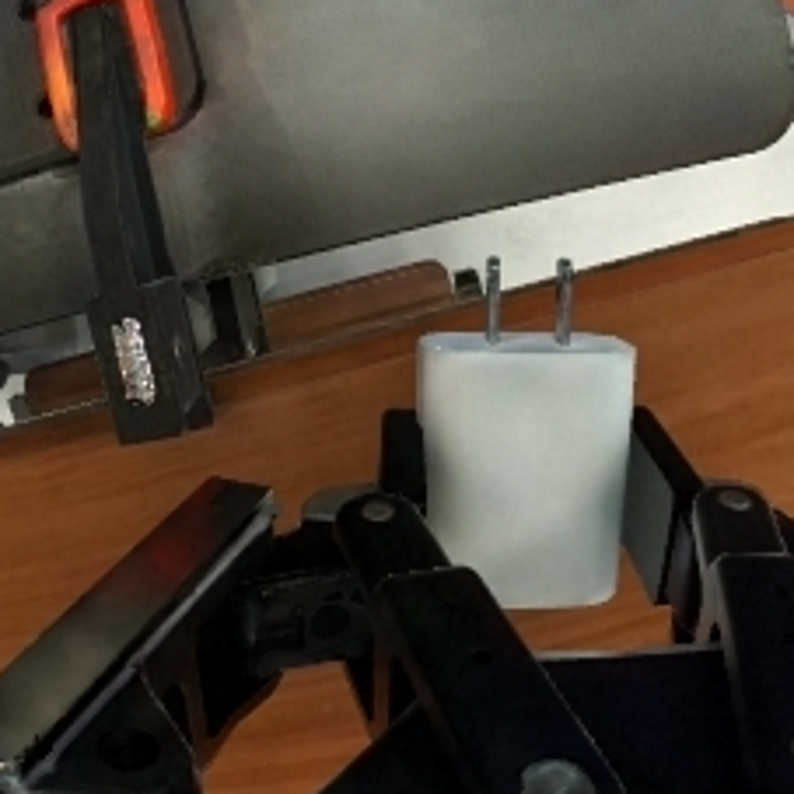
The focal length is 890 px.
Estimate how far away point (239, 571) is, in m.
0.108
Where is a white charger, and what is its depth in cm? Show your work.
Pixel: (543, 508)
Edge pixels: (423, 428), (629, 438)
Size in the image = sqrt((629 - 423)^2 + (438 - 428)^2) = 206 px
Physical size ≈ 3.6 cm
Depth = focal length * physical size / size in the image = 890 * 3.6 / 206 = 15.6 cm
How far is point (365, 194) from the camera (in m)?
0.221
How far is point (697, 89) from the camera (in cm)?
21.7
